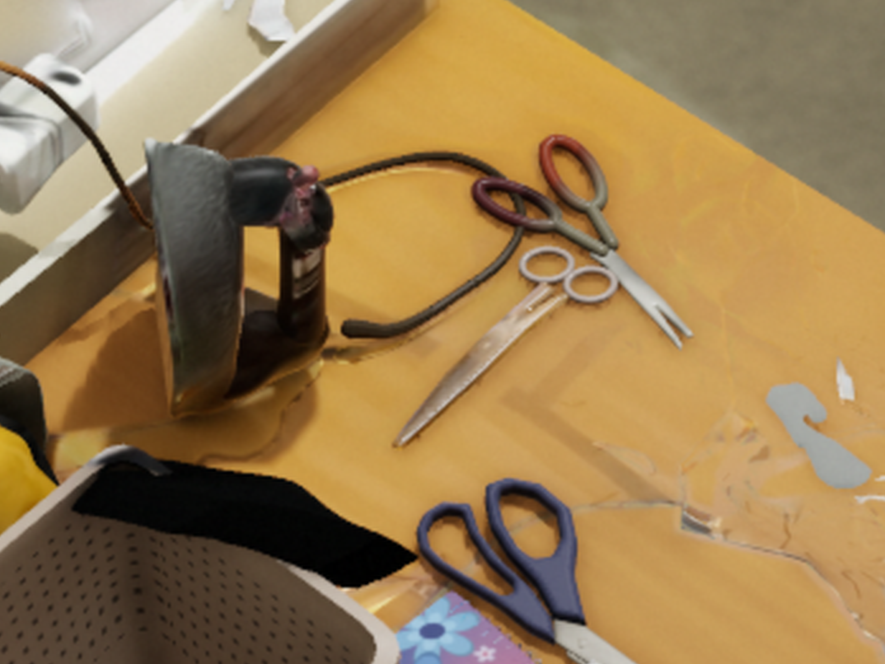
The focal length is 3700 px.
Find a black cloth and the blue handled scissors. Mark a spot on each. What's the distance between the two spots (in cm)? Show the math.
Black cloth: at (217, 499), depth ≈ 214.2 cm
Blue handled scissors: at (545, 571), depth ≈ 235.5 cm
Gap in the image plane ≈ 22.2 cm
Depth gap = 235.5 − 214.2 = 21.3 cm
Total distance = √(gap in the image plane² + depth gap²) = √(22.2² + 21.3²) = 30.8 cm
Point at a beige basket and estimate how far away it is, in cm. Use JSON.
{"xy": [57, 660], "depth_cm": 227.1}
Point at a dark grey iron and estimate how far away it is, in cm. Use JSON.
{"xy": [202, 329], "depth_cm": 236.5}
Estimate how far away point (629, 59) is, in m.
3.572
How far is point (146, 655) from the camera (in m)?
2.322
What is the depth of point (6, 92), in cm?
241.2
